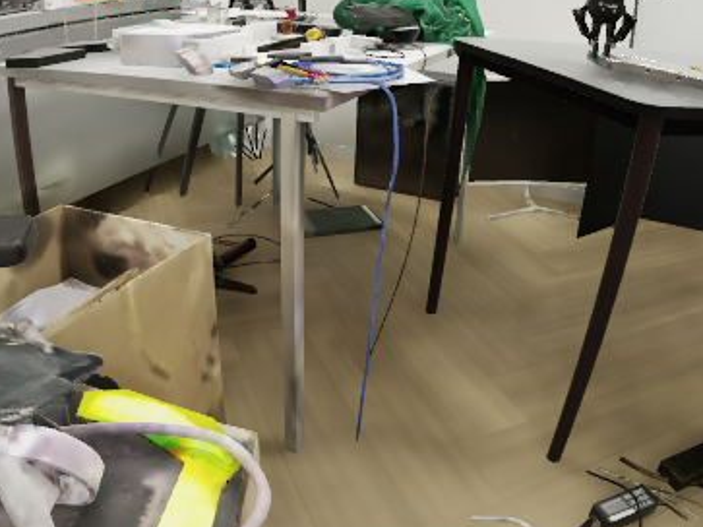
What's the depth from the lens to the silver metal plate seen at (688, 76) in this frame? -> Around 108cm
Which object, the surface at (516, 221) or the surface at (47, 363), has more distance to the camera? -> The surface at (516, 221)
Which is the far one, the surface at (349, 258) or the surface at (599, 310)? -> The surface at (349, 258)
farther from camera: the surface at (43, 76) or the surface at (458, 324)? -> The surface at (458, 324)
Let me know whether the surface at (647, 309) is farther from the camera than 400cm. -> Nope
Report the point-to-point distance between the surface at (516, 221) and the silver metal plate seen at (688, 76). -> Around 133cm
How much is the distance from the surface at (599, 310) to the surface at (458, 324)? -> Around 67cm
